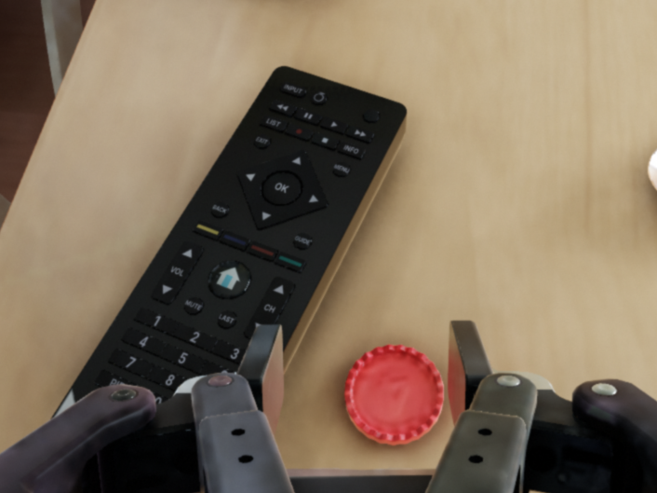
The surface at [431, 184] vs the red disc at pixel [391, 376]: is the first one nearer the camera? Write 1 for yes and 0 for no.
0
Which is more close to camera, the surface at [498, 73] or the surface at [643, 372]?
The surface at [643, 372].
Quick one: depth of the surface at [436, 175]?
28.6 centimeters.
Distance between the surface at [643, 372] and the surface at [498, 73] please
13.6 centimeters.
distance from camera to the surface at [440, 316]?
25.8 centimeters.
